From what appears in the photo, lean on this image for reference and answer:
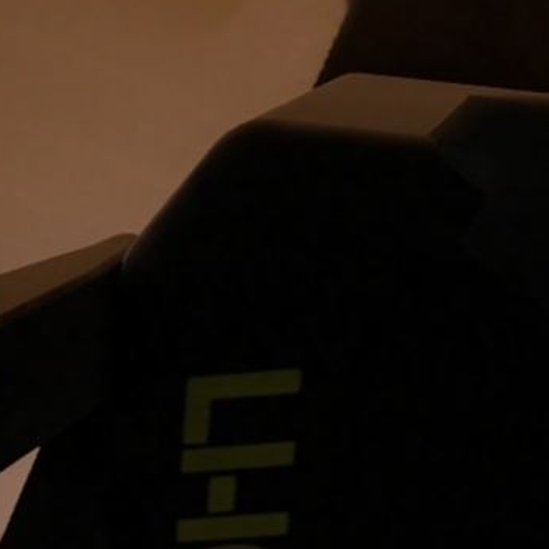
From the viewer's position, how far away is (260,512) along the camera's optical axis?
78 mm

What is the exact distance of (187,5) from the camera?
0.492 ft

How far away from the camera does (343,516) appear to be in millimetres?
77

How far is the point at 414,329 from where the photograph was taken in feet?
0.237

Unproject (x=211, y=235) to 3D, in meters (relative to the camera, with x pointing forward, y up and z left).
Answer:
(0.074, 0.003, 0.004)

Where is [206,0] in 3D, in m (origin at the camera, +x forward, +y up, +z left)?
(0.149, 0.041, 0.010)

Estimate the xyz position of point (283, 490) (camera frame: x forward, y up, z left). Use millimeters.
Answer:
(77, -16, -1)

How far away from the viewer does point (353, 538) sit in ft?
0.254

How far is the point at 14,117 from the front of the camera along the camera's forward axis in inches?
6.19

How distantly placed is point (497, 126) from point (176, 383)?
31mm

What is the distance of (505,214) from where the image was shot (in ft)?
0.226

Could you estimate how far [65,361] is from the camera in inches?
2.77

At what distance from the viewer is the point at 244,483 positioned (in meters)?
0.078
